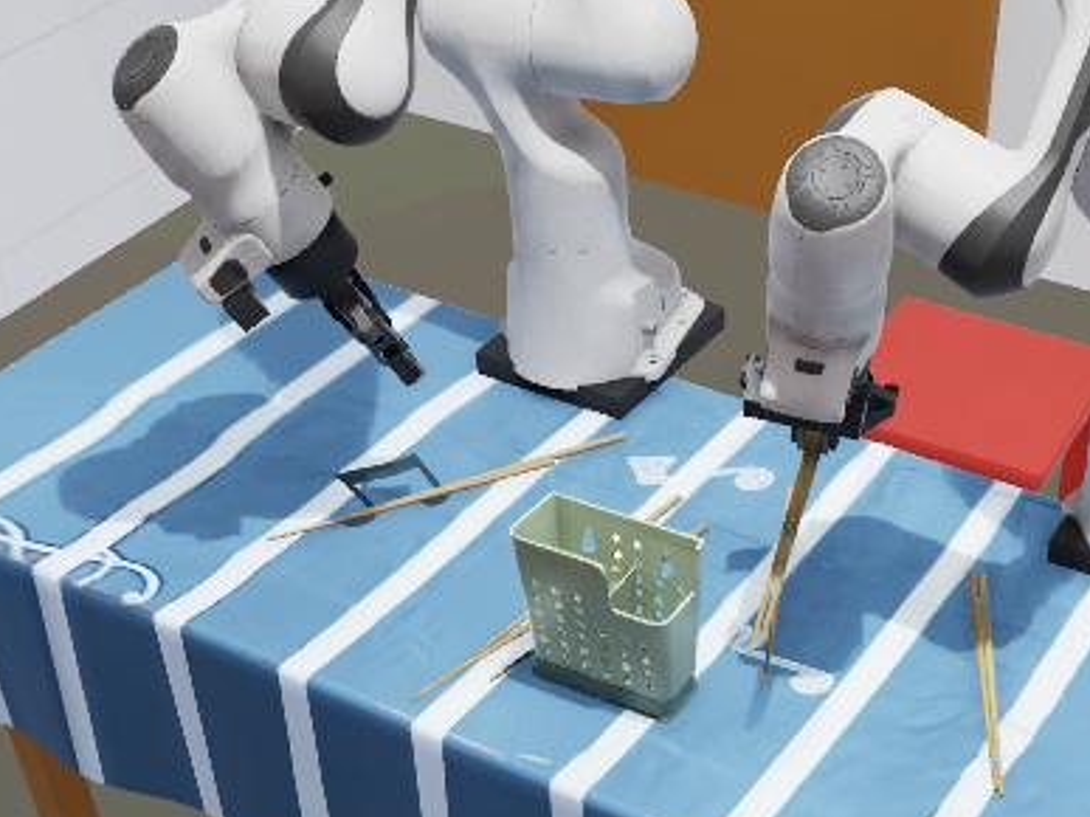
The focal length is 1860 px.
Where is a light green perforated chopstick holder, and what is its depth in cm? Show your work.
Position in the image: (590, 621)
Opposite edges: (518, 568), (698, 625)
Size in the image = sqrt((698 - 518)^2 + (625 - 568)^2) = 189 px
Real size ≈ 14.7 cm
Depth = focal length * real size / size in the image = 1860 * 14.7 / 189 = 144.7 cm
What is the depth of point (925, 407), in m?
2.222
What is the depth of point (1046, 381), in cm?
227.5
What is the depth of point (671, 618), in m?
1.429
